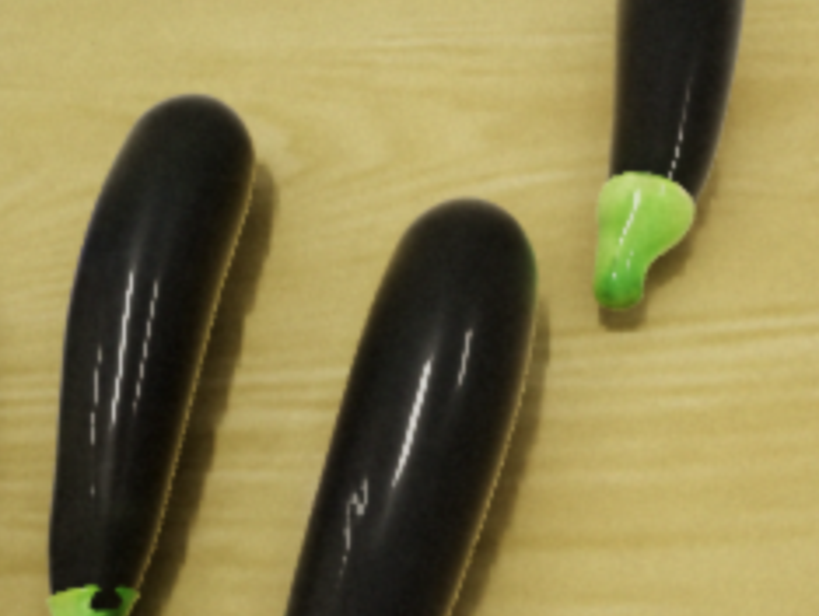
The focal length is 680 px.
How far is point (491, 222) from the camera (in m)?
0.168
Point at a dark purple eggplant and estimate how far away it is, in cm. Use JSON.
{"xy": [379, 558], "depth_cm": 13.2}
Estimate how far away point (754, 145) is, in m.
0.220
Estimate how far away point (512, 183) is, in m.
0.223
